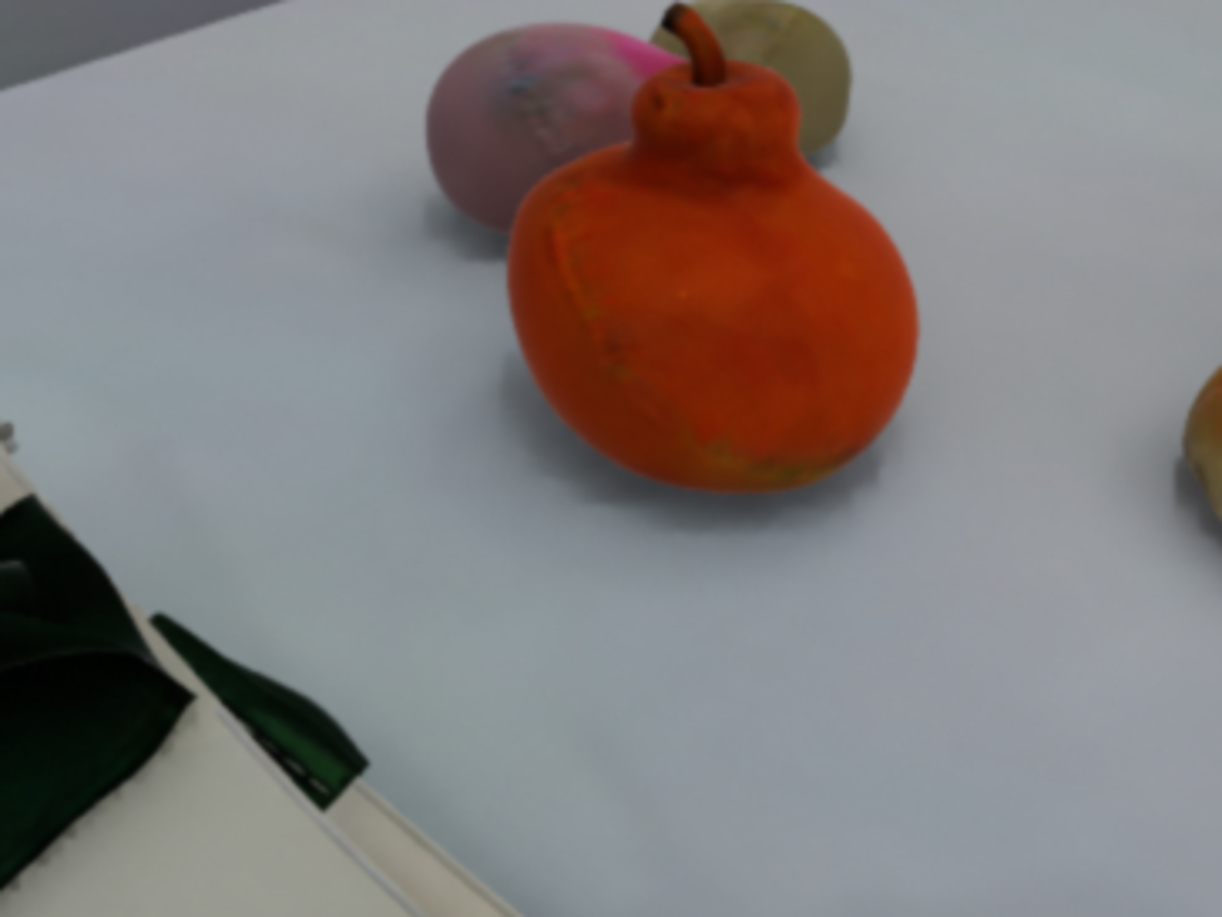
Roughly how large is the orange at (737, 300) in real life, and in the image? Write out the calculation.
Physical size: about 8.4 cm
Edges: (563, 168), (892, 417)
Apparent size = sqrt((892 - 563)^2 + (417 - 168)^2) = 413 px
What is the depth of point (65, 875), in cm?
12.9
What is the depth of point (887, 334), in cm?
24.6
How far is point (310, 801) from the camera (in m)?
0.143
